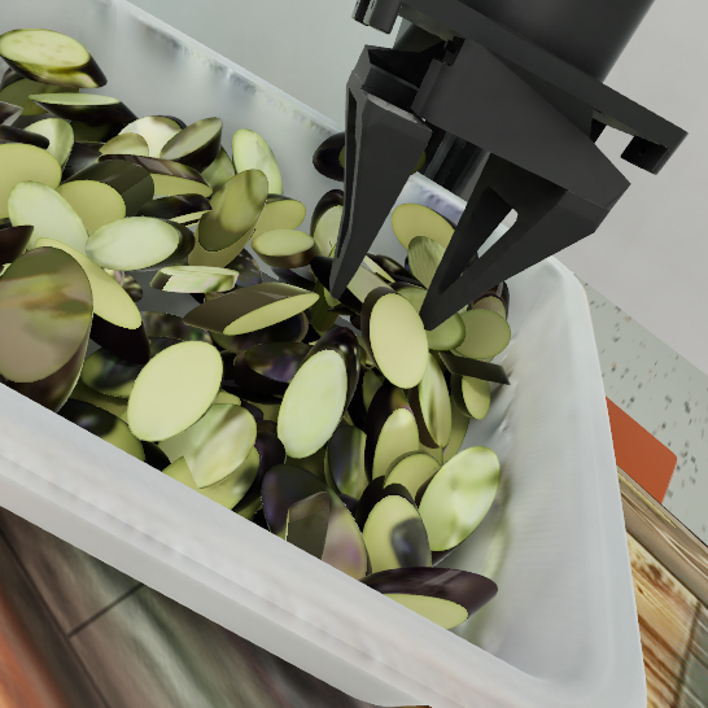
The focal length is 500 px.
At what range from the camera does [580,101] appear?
0.479 feet

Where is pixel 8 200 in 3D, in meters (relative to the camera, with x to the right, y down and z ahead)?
(-0.130, -0.058, 0.185)

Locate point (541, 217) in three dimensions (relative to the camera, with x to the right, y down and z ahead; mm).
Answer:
(61, -44, 167)

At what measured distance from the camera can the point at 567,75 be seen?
143 mm

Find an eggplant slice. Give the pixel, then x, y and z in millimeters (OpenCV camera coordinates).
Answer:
[384, 322], at (13, -13, 212)

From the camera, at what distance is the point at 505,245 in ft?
0.59

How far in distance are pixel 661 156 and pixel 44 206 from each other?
8.48 inches

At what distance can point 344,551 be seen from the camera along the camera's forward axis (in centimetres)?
15.3

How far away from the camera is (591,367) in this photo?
8.27 inches

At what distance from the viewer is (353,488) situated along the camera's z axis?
192 mm

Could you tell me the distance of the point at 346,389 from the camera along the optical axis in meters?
0.18

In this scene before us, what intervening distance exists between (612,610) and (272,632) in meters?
0.09

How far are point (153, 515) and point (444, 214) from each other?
228 mm

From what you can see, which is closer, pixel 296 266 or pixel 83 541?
pixel 83 541

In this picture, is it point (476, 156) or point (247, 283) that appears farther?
point (476, 156)

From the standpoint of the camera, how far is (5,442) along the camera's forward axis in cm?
9.0

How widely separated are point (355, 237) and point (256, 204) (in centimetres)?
7.9
